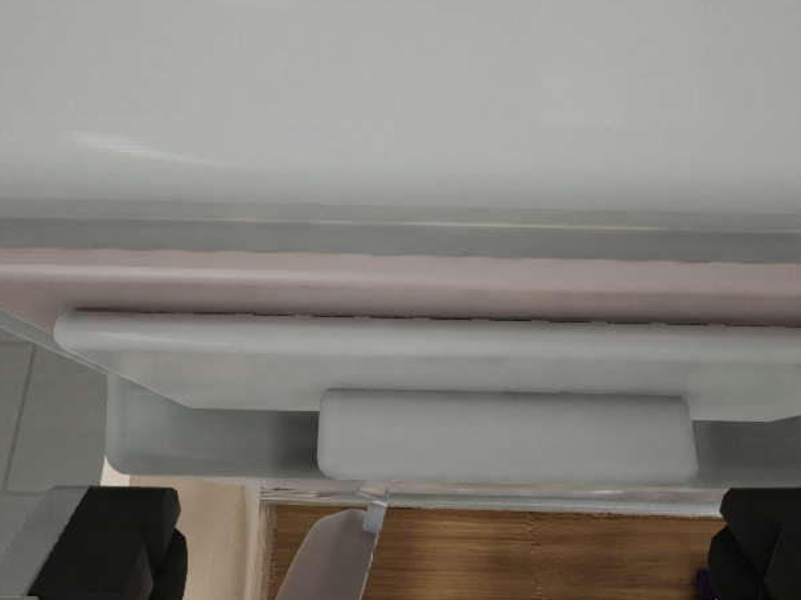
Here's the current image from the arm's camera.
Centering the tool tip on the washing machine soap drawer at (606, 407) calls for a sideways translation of 0.8 in to the right.
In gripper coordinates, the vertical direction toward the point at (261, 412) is down.
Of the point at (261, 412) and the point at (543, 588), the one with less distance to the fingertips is the point at (261, 412).
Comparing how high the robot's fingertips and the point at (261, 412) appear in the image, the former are lower.
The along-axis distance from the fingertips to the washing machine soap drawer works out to 0.2 in.
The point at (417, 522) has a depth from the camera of 18.8 in.
